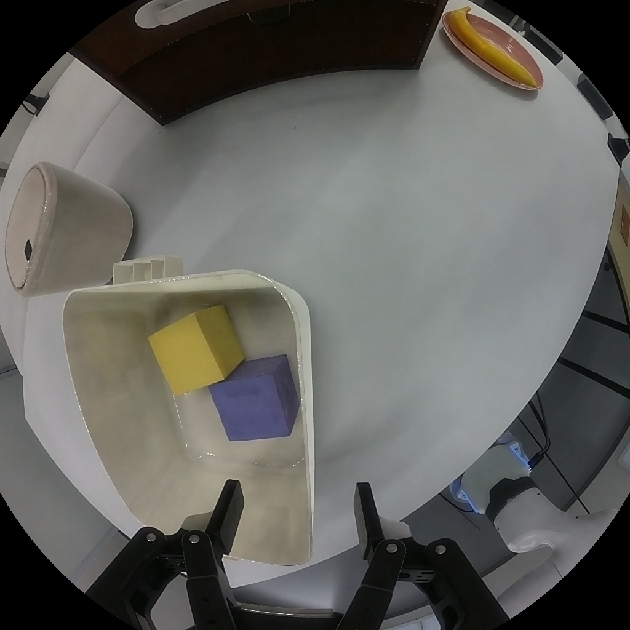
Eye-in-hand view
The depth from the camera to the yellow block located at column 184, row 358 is 190 mm.
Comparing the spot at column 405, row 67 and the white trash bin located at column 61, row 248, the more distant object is the spot at column 405, row 67.
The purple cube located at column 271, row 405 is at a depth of 194 mm.
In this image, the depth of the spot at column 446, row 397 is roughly 249 mm.
